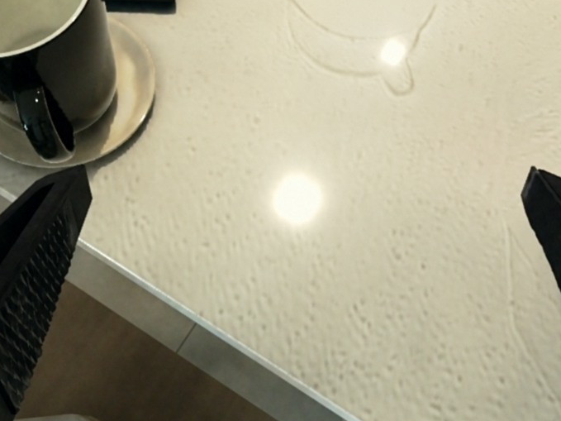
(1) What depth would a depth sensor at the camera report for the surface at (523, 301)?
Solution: roughly 0.309 m
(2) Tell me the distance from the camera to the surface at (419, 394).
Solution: roughly 0.287 m
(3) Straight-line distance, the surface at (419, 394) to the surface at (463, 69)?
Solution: roughly 0.218 m
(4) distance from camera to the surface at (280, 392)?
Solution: roughly 1.079 m
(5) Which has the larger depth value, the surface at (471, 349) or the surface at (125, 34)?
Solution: the surface at (125, 34)
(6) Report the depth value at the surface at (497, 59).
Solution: roughly 0.369 m
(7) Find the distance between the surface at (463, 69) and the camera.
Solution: roughly 0.365 m
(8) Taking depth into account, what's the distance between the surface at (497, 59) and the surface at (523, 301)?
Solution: roughly 0.169 m
